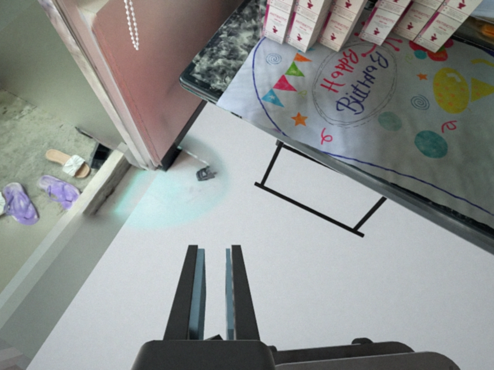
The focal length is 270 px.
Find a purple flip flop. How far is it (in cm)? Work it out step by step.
Pixel: (55, 184)
Edges: (53, 201), (64, 180)
Apparent size = √((64 − 53)² + (201 − 180)²) = 24 px
Physical size ≈ 10.4 cm
Distance = focal length × physical size ÷ apparent size = 270 × 10.4 ÷ 24 = 117.0 cm
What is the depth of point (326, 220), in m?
1.274
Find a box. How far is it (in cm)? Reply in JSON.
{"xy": [297, 32], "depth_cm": 74.9}
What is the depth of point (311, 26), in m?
0.711
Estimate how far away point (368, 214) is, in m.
1.173
